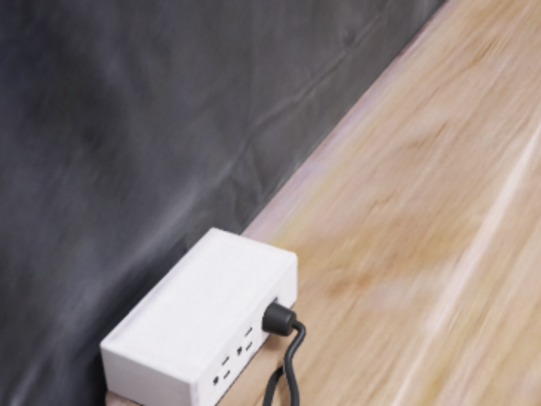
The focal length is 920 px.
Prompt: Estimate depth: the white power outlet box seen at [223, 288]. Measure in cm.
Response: Maybe 61.4 cm.

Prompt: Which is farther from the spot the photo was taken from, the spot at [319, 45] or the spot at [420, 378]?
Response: The spot at [319, 45] is the more distant one.

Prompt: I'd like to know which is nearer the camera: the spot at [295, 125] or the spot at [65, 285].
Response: the spot at [65, 285]

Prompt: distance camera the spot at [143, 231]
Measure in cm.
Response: I'd say 59.0 cm.

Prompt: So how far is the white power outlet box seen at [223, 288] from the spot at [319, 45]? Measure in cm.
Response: Straight line: 25.6 cm.

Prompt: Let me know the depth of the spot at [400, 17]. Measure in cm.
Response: About 96.6 cm.

